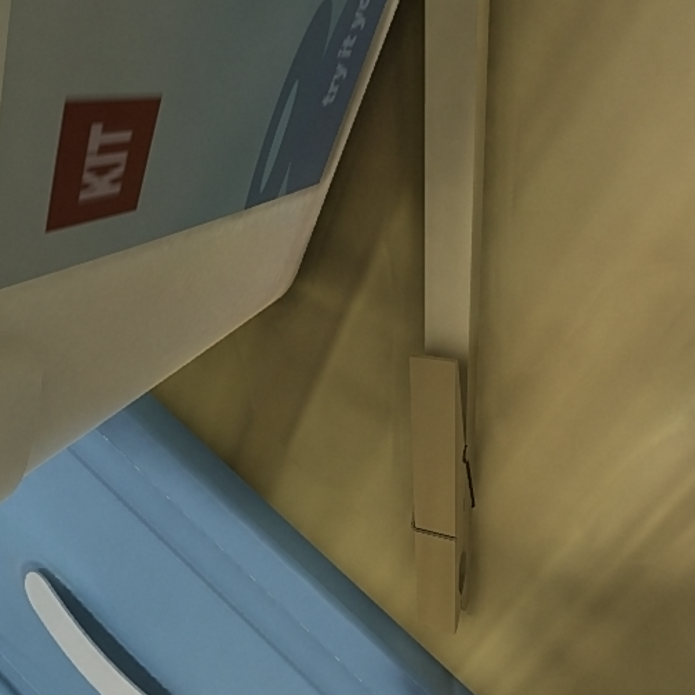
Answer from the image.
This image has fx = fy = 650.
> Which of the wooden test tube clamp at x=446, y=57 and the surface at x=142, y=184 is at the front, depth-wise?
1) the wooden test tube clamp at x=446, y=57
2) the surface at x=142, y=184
2
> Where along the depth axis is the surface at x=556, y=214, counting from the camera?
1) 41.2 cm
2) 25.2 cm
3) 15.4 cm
3
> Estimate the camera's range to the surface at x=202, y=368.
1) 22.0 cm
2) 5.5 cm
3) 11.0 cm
1
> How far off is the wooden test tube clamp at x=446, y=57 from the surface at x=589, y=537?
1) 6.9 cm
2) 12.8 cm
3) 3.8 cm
2
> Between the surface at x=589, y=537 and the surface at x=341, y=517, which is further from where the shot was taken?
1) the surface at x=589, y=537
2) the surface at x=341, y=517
2
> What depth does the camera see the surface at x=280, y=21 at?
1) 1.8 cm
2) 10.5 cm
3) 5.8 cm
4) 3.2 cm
2
